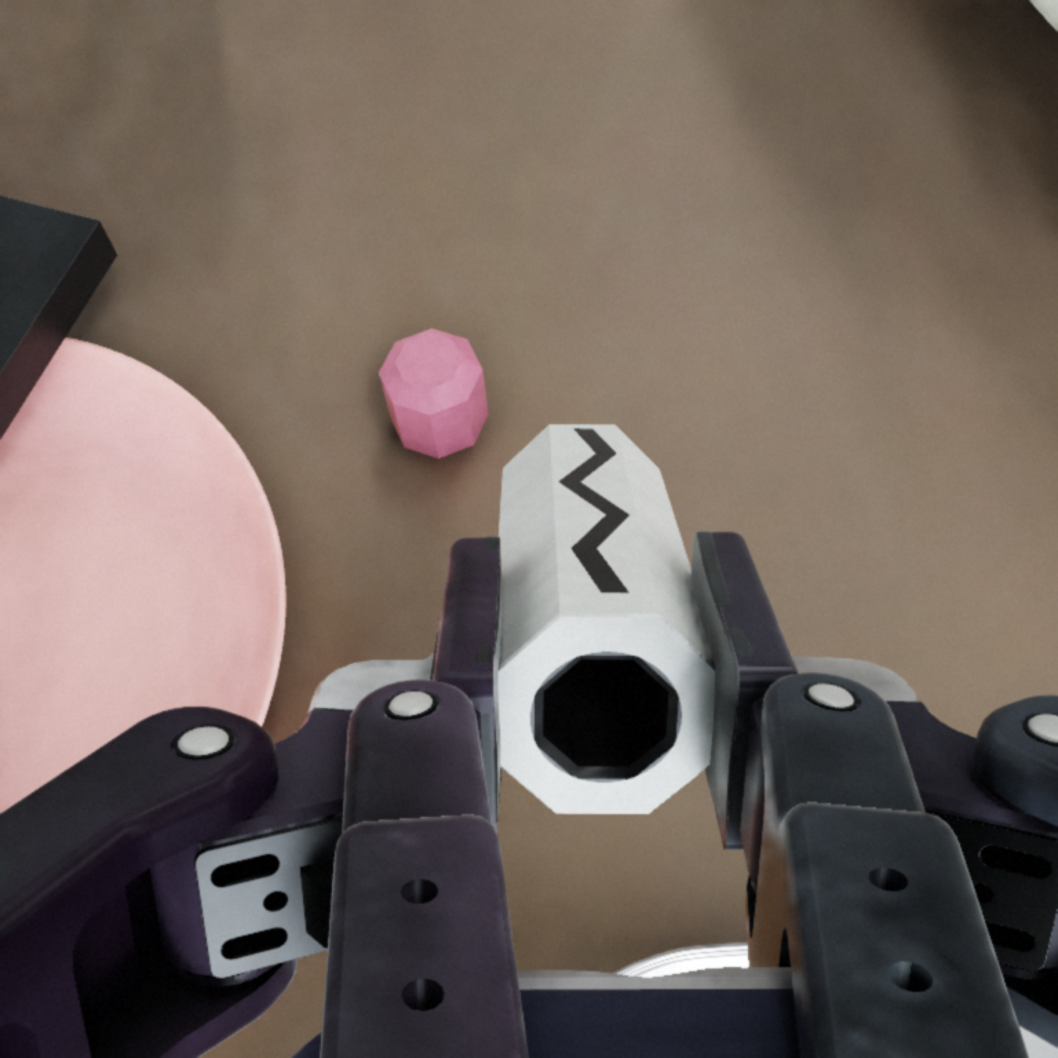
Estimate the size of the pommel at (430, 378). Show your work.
Physical size ≈ 3.7 cm
Opposite edges: (415, 334), (457, 450)
Size in the image = √((457 − 415)² + (450 − 334)²) = 123 px
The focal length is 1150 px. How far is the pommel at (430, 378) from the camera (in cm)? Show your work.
Depth = focal length × physical size / size in the image = 1150 × 3.7 / 123 = 34.6 cm
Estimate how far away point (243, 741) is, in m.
0.099
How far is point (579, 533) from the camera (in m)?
0.144
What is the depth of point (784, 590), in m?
0.328
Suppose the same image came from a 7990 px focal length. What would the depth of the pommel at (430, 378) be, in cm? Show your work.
Depth = focal length × physical size / size in the image = 7990 × 3.7 / 123 = 240.3 cm
